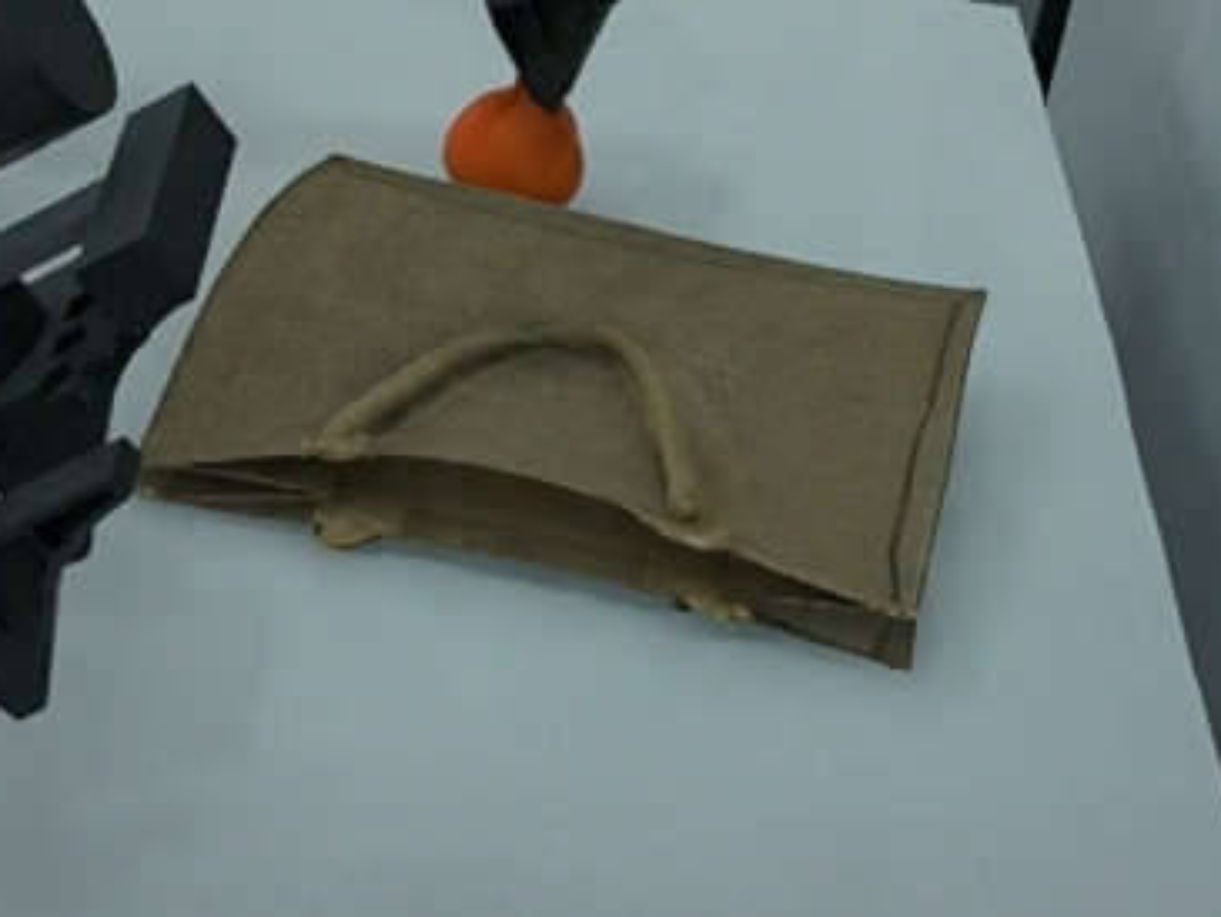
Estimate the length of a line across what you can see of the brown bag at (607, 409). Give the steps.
Physical size ≈ 38.4 cm
Endpoints: (194, 323), (946, 480)
Size in pixels = √((946 - 194)² + (480 - 323)²) = 768 px
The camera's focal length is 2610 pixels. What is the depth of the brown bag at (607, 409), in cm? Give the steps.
Distance = focal length · physical size / size in pixels = 2610 · 38.4 / 768 = 130.5 cm
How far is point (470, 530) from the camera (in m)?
1.253
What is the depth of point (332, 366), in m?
1.301
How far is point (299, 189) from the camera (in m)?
1.416
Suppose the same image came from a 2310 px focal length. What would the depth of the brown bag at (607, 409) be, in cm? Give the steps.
Distance = focal length · physical size / size in pixels = 2310 · 38.4 / 768 = 115.5 cm
